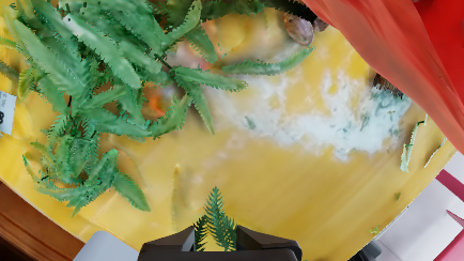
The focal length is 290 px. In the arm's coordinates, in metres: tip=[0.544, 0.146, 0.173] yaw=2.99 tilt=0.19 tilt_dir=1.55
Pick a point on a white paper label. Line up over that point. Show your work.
White paper label: at (5, 118)
Going straight down, the gripper lands at: (210, 172)
Error right in the image ≈ -0.213 m
Error up in the image ≈ 0.059 m
Image right, in the arm's axes = (cos(yaw), sin(yaw)) = (cos(2.99), sin(2.99)) = (-0.989, 0.151)
Image up, in the arm's axes = (-sin(yaw), cos(yaw)) = (-0.151, -0.989)
Move = error right × image right + error up × image up = -0.213 × (-0.989, 0.151) + 0.059 × (-0.151, -0.989) = (0.202, -0.091) m
Target = tip + move = (0.544, 0.146) + (0.202, -0.091) = (0.746, 0.055) m
Distance to move = √(0.202² + (-0.091)²) = 0.222 m
Lined up to begin with (within 0.02 m)? 0.222 ≥ 0.02, so no
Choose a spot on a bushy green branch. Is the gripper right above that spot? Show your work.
Bushy green branch: at (107, 179)
Going straight down, the gripper lands at: (210, 172)
Error right in the image ≈ -0.097 m
Error up in the image ≈ 0.003 m
Image right, in the arm's axes = (cos(yaw), sin(yaw)) = (cos(2.99), sin(2.99)) = (-0.989, 0.151)
Image up, in the arm's axes = (-sin(yaw), cos(yaw)) = (-0.151, -0.989)
Move = error right × image right + error up × image up = -0.097 × (-0.989, 0.151) + 0.003 × (-0.151, -0.989) = (0.095, -0.018) m
Target = tip + move = (0.544, 0.146) + (0.095, -0.018) = (0.639, 0.128) m
Distance to move = √(0.095² + (-0.018)²) = 0.097 m
Lined up (within 0.02 m)? 0.097 ≥ 0.02, so no
